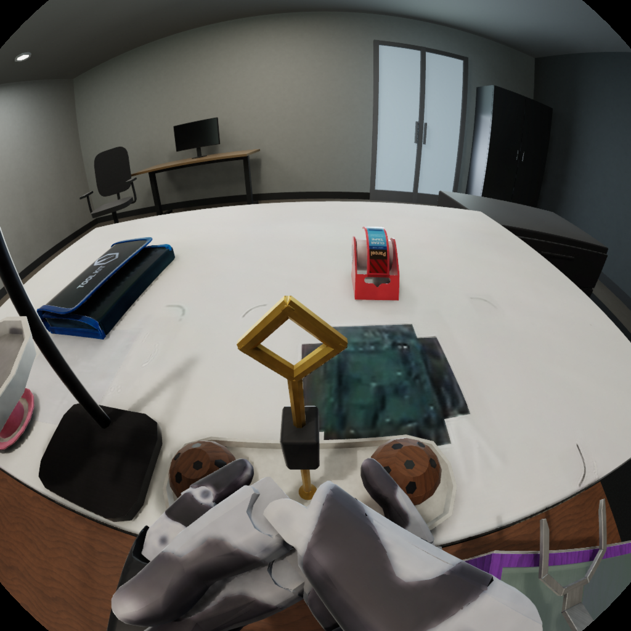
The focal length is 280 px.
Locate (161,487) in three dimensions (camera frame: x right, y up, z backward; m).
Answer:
(-0.117, -0.131, -0.167)

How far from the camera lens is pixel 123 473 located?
0.16 m

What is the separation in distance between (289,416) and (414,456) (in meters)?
0.09

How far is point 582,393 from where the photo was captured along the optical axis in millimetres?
213

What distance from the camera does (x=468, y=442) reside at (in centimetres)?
19.6

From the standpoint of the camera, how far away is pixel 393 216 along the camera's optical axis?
646 mm

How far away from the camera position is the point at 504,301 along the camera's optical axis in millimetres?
357

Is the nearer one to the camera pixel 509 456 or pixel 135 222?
pixel 509 456

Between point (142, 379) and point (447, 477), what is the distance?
0.29 m

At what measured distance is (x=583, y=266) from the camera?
0.90 meters

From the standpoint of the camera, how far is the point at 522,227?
869mm

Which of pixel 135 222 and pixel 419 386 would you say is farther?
pixel 135 222

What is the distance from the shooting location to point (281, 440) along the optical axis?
4.19 inches

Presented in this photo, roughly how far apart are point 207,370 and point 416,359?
0.21 m

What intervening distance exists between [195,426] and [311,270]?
0.28 metres

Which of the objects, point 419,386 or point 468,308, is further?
point 468,308

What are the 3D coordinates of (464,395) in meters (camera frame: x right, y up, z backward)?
(0.139, -0.075, -0.235)
